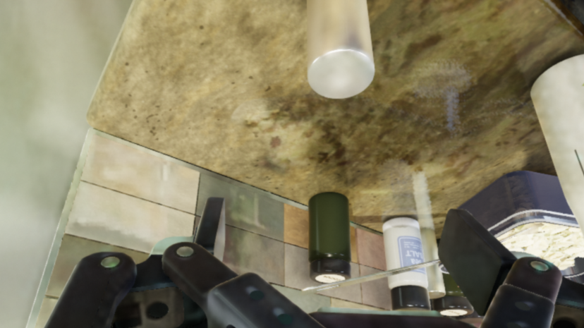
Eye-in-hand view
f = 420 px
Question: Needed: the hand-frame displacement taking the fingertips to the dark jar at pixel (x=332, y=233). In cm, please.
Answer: 4.1 centimeters to the right; 13.0 centimeters down; 21.6 centimeters forward.

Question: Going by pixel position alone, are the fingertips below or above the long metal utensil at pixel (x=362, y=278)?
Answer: Above.

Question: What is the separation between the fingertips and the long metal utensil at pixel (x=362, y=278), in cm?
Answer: Roughly 21.1 centimeters.

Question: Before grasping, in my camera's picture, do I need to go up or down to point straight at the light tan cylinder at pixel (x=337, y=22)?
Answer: Up.

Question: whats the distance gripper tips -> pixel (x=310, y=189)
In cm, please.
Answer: Roughly 27.6 centimeters.

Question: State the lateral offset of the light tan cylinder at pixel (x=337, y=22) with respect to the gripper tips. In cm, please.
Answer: 0.7 centimeters to the right.

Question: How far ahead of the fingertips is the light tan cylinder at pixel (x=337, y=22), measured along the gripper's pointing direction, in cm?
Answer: Roughly 5.4 centimeters.

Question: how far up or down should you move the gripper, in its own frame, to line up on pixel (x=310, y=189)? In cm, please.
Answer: 9.9 centimeters down.

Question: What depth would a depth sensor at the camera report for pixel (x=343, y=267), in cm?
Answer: Roughly 41.0 centimeters.

